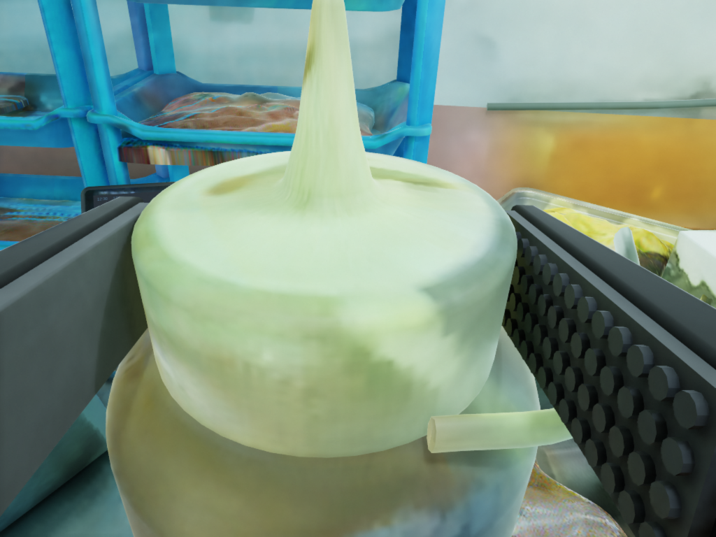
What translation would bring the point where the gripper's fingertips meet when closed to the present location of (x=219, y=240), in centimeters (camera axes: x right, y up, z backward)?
(-1.4, -0.1, 3.1)

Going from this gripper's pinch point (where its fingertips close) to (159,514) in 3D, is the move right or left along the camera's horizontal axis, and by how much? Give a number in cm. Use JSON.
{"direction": "left", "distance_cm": 2.4}

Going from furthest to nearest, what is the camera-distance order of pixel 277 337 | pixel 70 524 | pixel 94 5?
pixel 94 5, pixel 70 524, pixel 277 337

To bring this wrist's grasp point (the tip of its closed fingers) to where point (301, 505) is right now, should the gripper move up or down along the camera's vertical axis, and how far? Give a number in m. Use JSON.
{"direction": "down", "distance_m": 0.039}

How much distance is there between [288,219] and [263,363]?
0.023m

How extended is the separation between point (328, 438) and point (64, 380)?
0.035 m

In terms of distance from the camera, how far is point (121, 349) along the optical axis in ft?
0.270

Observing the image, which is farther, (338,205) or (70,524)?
(70,524)

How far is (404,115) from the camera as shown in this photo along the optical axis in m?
0.538

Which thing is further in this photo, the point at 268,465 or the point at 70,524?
the point at 70,524

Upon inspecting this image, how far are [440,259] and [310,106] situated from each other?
3.0cm

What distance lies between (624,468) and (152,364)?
0.247 ft

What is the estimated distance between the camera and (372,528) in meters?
0.075

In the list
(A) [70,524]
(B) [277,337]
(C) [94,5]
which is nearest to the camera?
(B) [277,337]

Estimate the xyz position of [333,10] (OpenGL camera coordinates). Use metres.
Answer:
(-0.003, 0.036, -0.073)

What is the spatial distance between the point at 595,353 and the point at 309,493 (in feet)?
0.143

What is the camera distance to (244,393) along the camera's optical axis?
0.238ft

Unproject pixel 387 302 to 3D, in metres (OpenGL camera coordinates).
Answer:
(0.004, -0.004, -0.068)

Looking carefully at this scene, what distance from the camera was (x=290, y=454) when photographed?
7.7 centimetres

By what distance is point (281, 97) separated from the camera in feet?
1.950

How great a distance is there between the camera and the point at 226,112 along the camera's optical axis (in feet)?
1.725

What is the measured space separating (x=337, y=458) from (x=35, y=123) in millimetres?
521

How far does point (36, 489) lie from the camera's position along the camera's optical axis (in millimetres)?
340

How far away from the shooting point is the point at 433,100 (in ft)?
1.518

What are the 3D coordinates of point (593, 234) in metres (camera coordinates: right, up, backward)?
(0.264, 0.038, -0.592)

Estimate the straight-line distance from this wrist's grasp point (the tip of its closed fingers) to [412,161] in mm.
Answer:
25

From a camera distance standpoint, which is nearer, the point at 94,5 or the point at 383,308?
the point at 383,308
